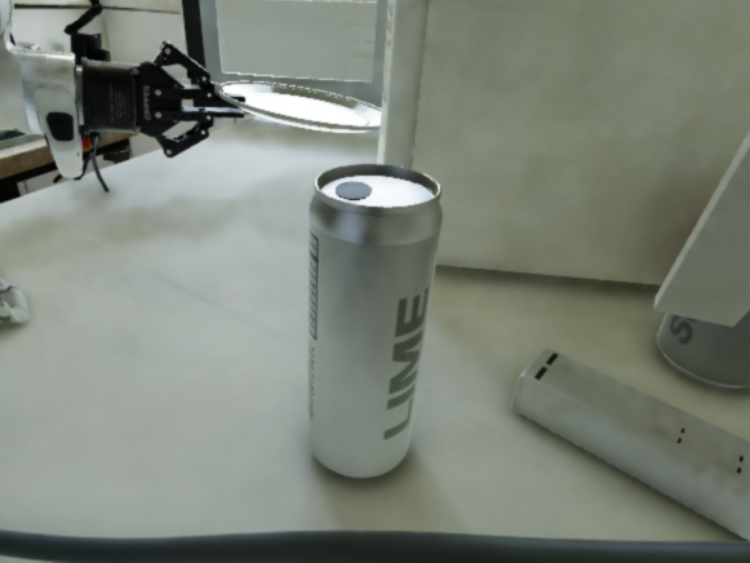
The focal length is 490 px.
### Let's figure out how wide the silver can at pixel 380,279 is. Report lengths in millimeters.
55 millimeters

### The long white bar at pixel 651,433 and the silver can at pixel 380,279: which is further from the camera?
the long white bar

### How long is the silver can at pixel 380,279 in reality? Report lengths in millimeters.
157 millimeters

